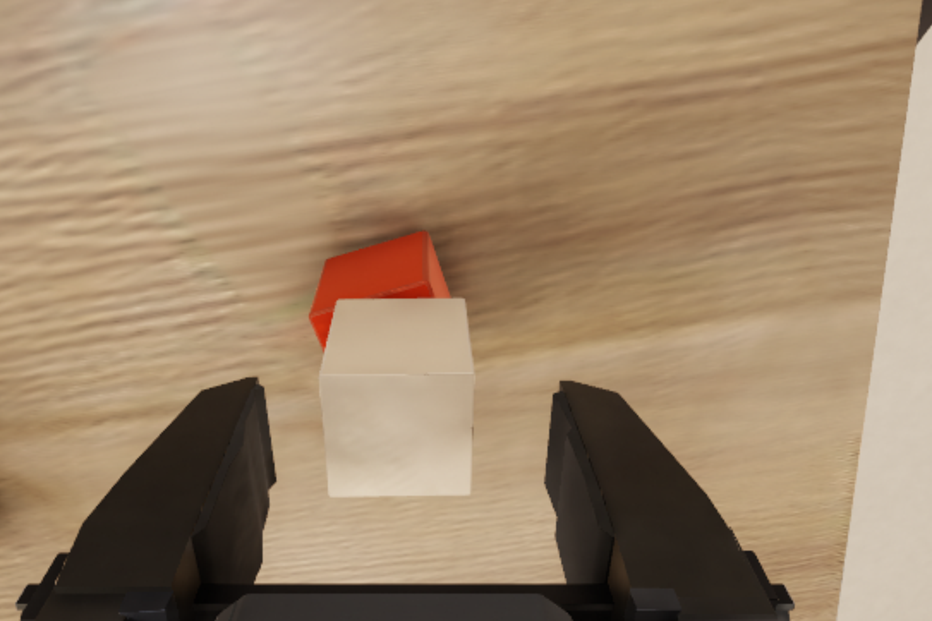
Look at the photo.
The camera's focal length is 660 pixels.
need to line the fingers up with the red cube located at (361, 275), which way, left or right?
a. left
b. right
a

Across and up/down, how far is the point at (433, 2) from where the TCP is pointing?
a. right 0 cm, then down 7 cm
b. right 0 cm, then up 7 cm
b

how much further does the gripper need to advance to be level with the red cube located at (361, 275)
a. 7 cm
b. 2 cm
c. 4 cm
d. 3 cm
c

Teleop check — nudging the hand 10 cm forward, would it still be short of the point at (433, 2)?
a. No
b. Yes
a

